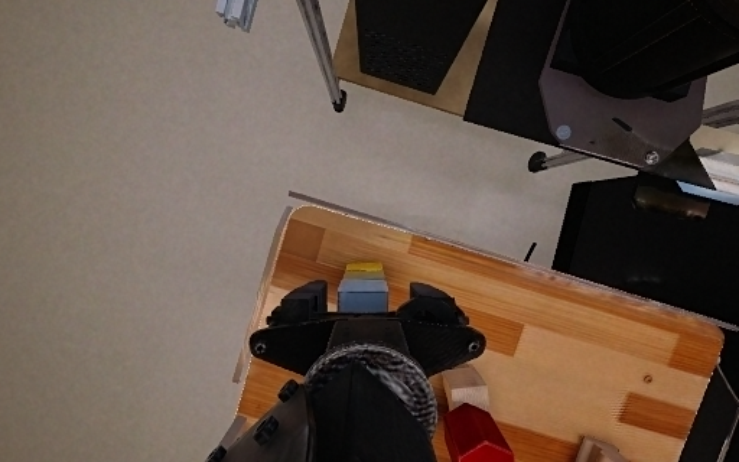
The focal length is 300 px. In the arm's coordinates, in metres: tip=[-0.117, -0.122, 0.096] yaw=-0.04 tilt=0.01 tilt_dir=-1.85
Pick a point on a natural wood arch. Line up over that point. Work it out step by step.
Natural wood arch: at (456, 381)
Going straight down, the gripper lands at: (368, 297)
Offset right in the picture ≈ 0.072 m
Offset up in the picture ≈ -0.082 m
Picture right, in the arm's axes = (cos(yaw), sin(yaw)) = (cos(-0.04), sin(-0.04)) = (0.999, -0.040)
Picture up, in the arm's axes = (-sin(yaw), cos(yaw)) = (0.040, 0.999)
Move = offset right · picture right + offset up · picture up = 0.072 · (0.999, -0.040) + (-0.082) · (0.040, 0.999) = (0.069, -0.085) m
Target = tip + move = (-0.117, -0.122) + (0.069, -0.085) = (-0.048, -0.207) m
Distance to move = √(0.069² + (-0.085)²) = 0.109 m
Already lined up (within 0.02 m)? 0.109 ≥ 0.02, so no
